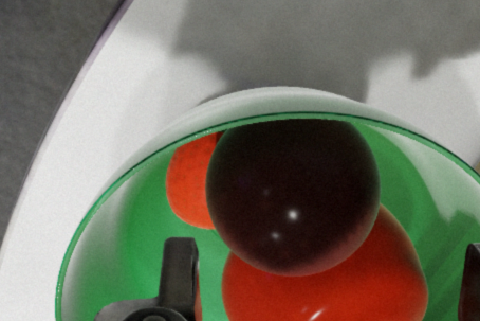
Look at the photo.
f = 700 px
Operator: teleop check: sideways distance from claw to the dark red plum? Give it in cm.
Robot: left: 0.9 cm
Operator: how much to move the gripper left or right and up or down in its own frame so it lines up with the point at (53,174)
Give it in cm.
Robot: left: 9.2 cm, then down: 1.9 cm
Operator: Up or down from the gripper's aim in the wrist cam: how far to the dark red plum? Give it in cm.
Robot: up: 0.9 cm
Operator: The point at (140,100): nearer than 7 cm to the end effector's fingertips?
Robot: no
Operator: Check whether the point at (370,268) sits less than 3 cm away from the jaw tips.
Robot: no
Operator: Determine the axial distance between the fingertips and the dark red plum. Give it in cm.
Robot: about 3.0 cm
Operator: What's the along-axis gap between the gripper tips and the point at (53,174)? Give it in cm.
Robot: about 12.5 cm
